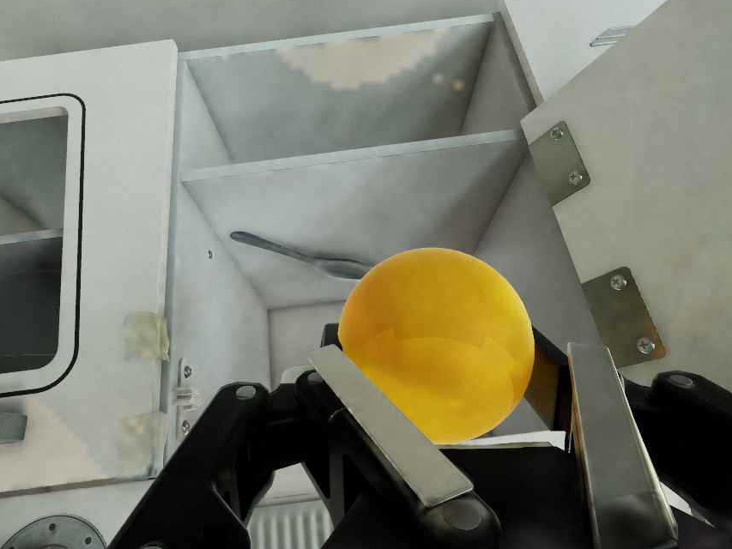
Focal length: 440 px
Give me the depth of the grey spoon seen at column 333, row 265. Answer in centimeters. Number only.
43.7
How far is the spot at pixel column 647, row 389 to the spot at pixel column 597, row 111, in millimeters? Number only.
179
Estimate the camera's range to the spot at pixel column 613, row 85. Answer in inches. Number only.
9.5
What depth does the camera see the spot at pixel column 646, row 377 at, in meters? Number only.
0.217
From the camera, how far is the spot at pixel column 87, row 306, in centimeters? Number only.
23.6
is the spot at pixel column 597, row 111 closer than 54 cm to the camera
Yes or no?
yes
